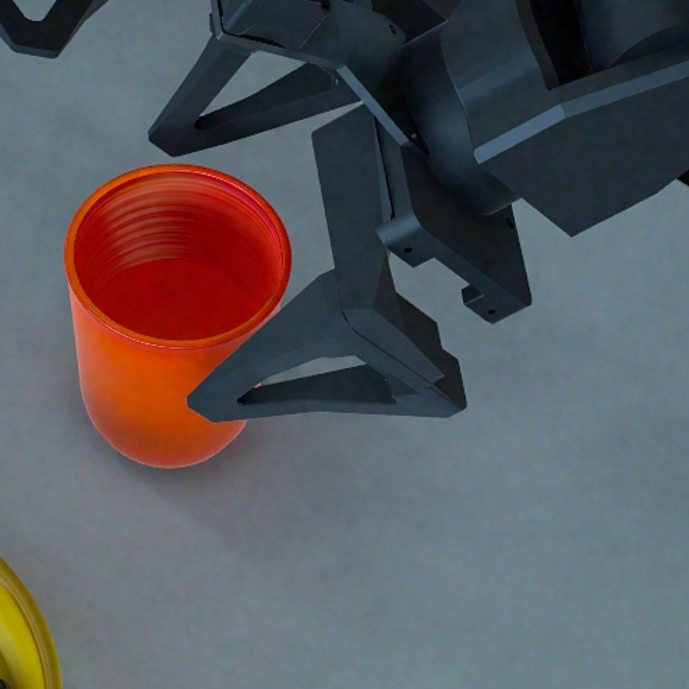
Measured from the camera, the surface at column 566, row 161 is 92 centimetres away.
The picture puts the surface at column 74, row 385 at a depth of 106 centimetres.
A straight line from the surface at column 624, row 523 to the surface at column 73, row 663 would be 19 centimetres long.
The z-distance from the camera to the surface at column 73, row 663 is 100 centimetres.
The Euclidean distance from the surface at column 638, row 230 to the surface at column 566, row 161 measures 20 centimetres.
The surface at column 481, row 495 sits 105 centimetres from the camera.
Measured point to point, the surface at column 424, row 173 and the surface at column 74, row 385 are 18 centimetres apart.
